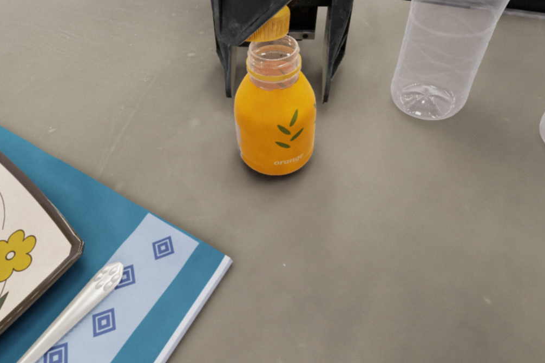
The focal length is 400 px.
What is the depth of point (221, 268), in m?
0.276
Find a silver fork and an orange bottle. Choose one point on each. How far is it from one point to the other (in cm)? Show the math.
Silver fork: pixel (109, 273), depth ≈ 27.8 cm
Orange bottle: pixel (275, 131), depth ≈ 29.3 cm
Gap across the image ≈ 15.3 cm
Depth gap = 29.3 − 27.8 = 1.5 cm
Distance = √(gap across the image² + depth gap²) = √(15.3² + 1.5²) = 15.4 cm
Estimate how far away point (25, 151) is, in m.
0.378
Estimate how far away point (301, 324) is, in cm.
24.9
